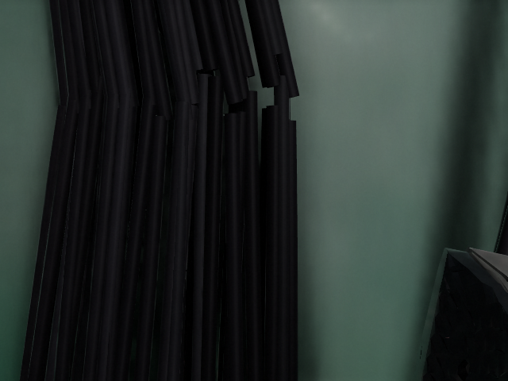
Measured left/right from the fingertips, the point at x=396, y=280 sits 5 centimetres right.
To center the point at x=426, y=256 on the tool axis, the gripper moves 6 centimetres right and 1 centimetre down.
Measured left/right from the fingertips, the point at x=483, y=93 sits 7 centimetres right.
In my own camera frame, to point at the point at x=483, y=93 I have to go up.
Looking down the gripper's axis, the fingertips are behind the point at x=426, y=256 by 4 centimetres.
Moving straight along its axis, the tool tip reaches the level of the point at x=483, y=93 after 6 centimetres.
